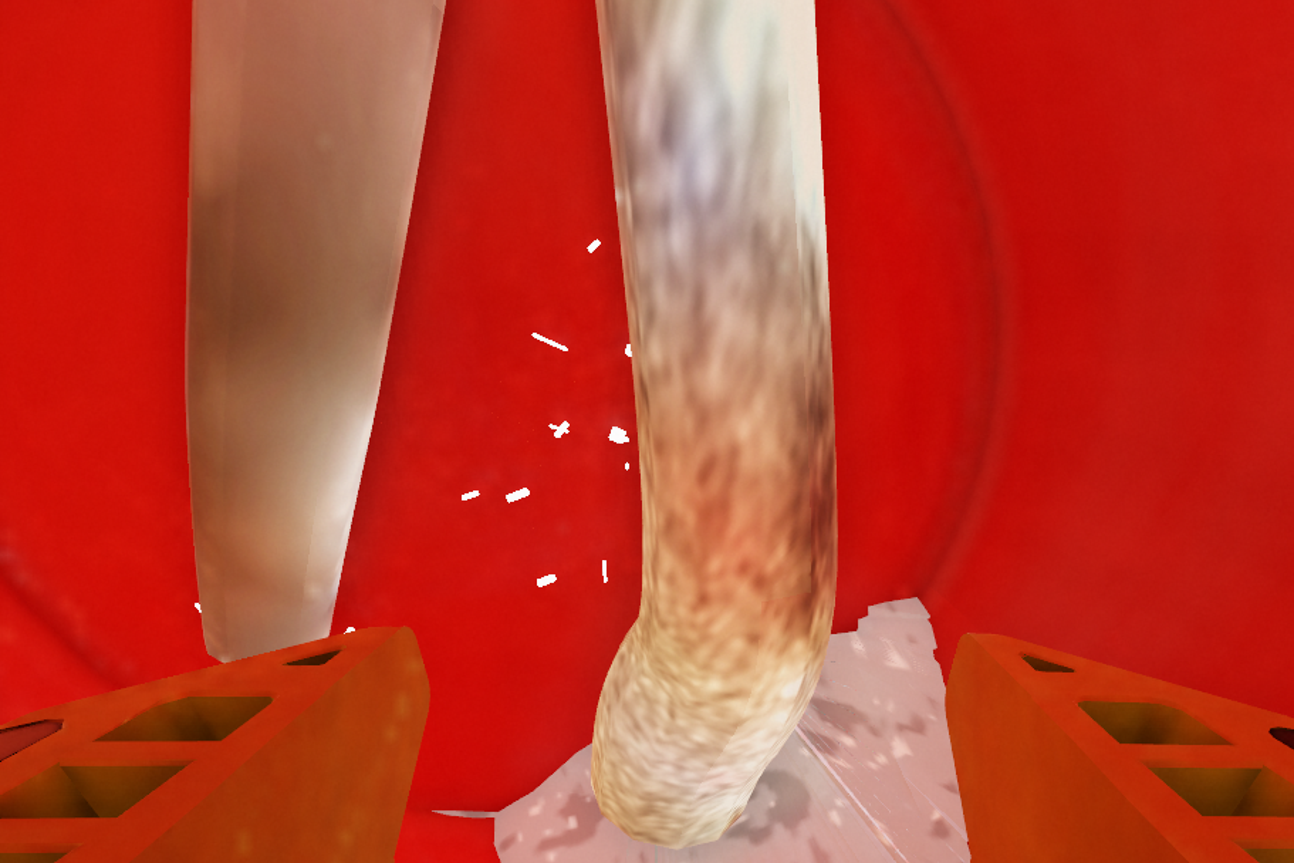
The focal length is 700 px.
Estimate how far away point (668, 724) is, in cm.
13.6
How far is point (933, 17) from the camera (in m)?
0.123
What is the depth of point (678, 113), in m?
0.099
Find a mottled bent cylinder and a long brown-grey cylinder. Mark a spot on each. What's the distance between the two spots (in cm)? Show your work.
Mottled bent cylinder: pixel (739, 151), depth ≈ 10.0 cm
Long brown-grey cylinder: pixel (294, 376), depth ≈ 10.9 cm
Offset in the image plane ≈ 7.6 cm
Depth offset = 10.9 - 10.0 = 0.9 cm
Straight-line distance = √(offset in the image plane² + depth offset²) = √(7.6² + 0.9²) = 7.7 cm
